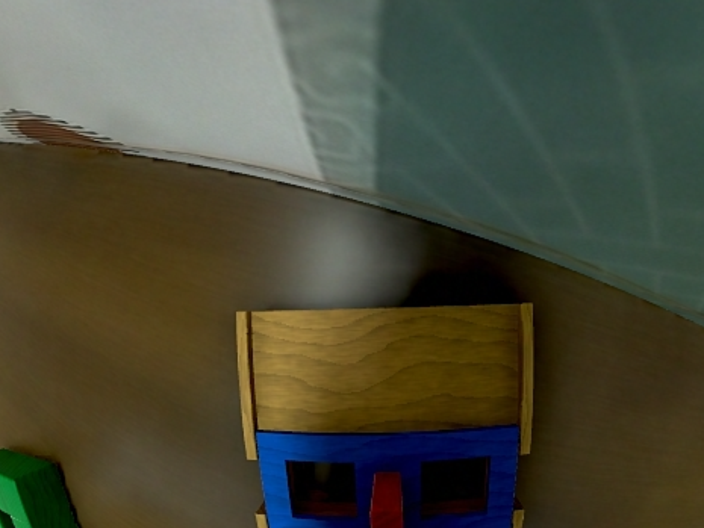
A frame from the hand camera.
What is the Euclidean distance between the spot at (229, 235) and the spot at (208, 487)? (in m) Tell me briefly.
Between the spot at (229, 235) and the spot at (208, 487), the distance is 0.105 metres.

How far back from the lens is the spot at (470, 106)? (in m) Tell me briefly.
The spot at (470, 106) appears at a camera distance of 0.063 metres.

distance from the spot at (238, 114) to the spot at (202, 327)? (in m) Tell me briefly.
Measured in 3D, the distance from the spot at (238, 114) to the spot at (202, 327) is 0.080 metres.

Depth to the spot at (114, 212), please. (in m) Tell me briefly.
The camera is separated from the spot at (114, 212) by 0.143 metres.

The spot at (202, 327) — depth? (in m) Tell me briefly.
The spot at (202, 327) is at a depth of 0.129 metres.

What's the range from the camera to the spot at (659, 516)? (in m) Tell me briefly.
Relative to the camera, the spot at (659, 516) sits at a depth of 0.090 metres.

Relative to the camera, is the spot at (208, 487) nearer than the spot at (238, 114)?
no

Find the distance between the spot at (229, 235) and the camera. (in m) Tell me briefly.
Along the camera's viewing axis, the spot at (229, 235) is 0.133 metres out.

